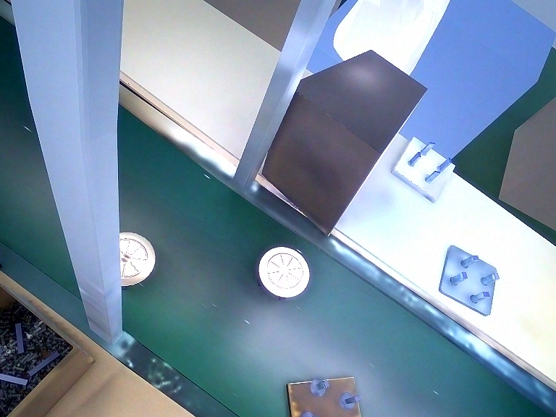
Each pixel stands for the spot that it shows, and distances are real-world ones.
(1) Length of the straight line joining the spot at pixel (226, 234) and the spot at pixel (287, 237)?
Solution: 0.141 m
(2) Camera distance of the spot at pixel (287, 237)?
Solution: 1.067 m
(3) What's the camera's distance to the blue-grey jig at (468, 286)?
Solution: 1.121 m
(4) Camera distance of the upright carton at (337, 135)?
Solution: 0.858 m
